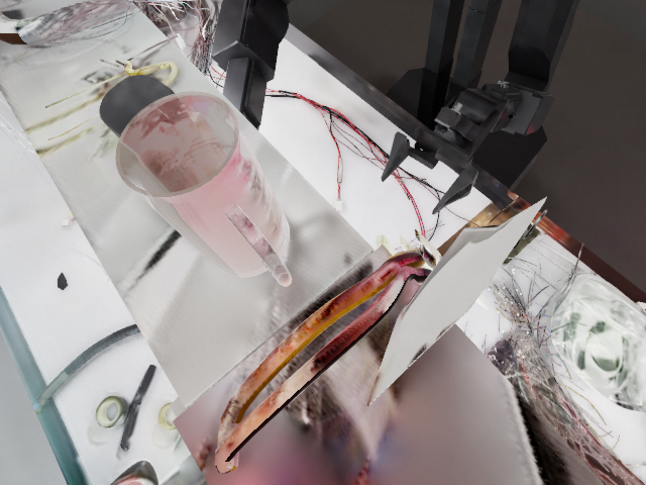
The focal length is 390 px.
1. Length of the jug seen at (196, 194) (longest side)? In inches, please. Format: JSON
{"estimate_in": 6.9}
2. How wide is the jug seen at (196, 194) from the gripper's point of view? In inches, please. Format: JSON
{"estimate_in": 3.4}
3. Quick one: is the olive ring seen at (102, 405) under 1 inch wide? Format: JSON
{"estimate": false}
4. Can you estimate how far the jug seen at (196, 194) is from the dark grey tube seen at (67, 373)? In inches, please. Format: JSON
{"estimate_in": 27.3}
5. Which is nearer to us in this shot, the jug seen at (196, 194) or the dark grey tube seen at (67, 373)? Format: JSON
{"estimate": "jug"}
